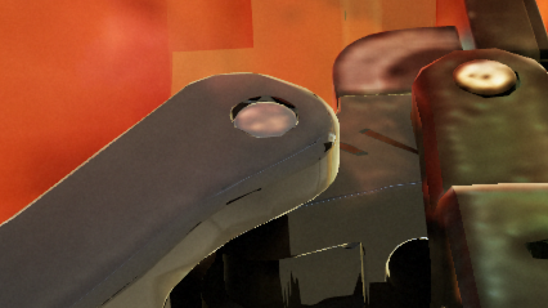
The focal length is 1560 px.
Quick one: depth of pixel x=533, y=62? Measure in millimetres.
It's roughly 128 mm from the lens.
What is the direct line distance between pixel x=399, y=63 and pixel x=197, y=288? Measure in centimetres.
Best guess: 2.7 cm.
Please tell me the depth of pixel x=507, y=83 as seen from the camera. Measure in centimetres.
12.4 cm.
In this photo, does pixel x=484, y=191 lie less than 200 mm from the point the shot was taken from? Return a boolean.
true
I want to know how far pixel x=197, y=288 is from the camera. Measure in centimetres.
The camera is 13.3 cm from pixel x=197, y=288.
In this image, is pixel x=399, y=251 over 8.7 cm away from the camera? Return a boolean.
true
